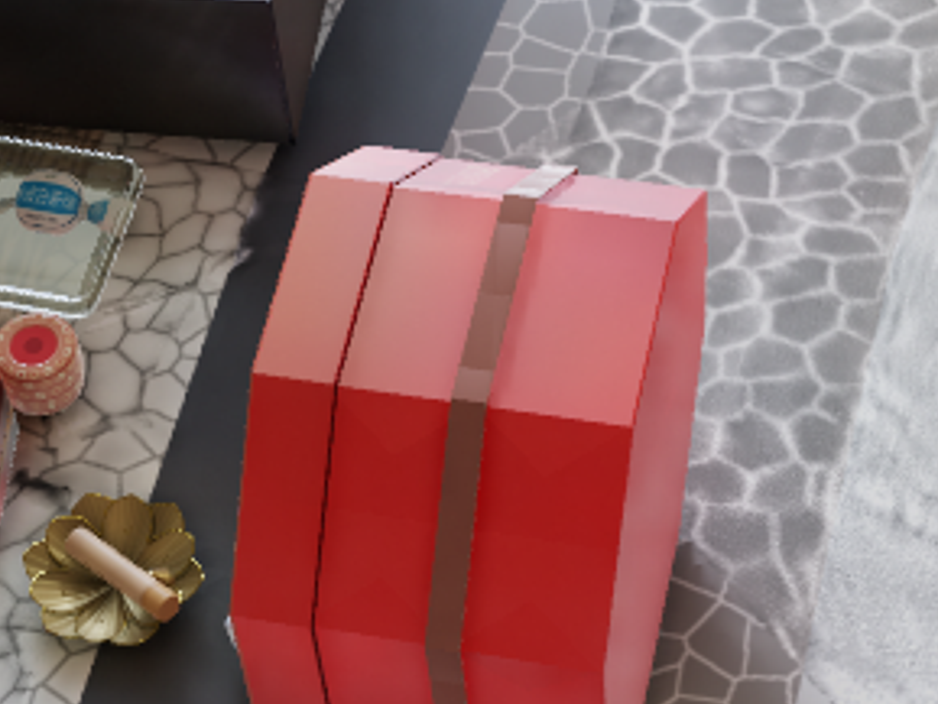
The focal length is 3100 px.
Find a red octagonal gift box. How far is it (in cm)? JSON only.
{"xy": [309, 647], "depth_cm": 133.2}
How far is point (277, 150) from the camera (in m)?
1.69
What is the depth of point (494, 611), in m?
1.30
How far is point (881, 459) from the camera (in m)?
1.54
